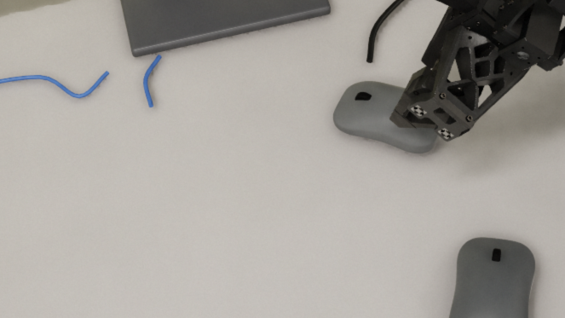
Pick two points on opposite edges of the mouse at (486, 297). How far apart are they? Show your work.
Actual size: about 6.1 cm
Edge pixels: (454, 293), (529, 304)
Apparent size = sqrt((529 - 454)^2 + (304 - 293)^2) = 76 px
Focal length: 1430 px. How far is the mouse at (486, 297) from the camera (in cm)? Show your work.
Distance from the camera = focal length * actual size / apparent size = 1430 * 6.1 / 76 = 114.8 cm
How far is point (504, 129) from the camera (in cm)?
129.8
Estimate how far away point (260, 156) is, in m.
1.305
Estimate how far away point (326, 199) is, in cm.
127.0
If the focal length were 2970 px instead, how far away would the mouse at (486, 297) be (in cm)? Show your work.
Distance from the camera = focal length * actual size / apparent size = 2970 * 6.1 / 76 = 238.4 cm
